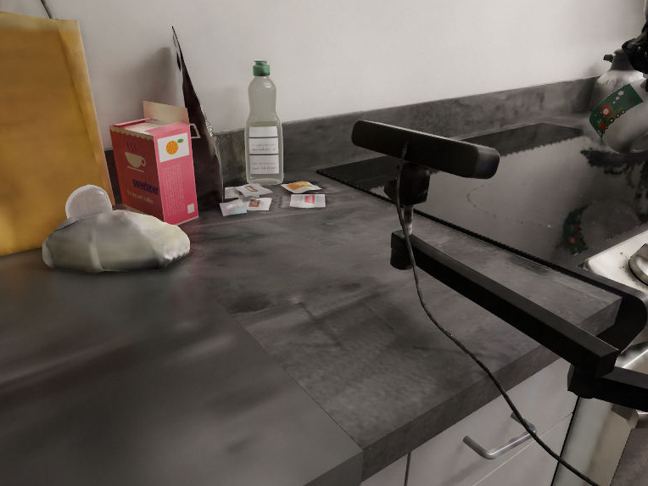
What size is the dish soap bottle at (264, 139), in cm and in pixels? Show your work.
True span ≈ 19.7 cm
Edge pixels: (264, 76), (264, 184)
Span in the image = 184 − 76 = 108 px
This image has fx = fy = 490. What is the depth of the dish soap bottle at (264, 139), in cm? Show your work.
Depth = focal length × true span / span in the image = 490 × 19.7 / 108 = 89.4 cm
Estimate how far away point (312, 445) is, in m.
0.369
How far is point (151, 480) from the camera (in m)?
0.344
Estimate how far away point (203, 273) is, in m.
0.621
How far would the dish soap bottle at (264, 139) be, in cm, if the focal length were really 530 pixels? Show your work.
Depth = focal length × true span / span in the image = 530 × 19.7 / 108 = 96.7 cm
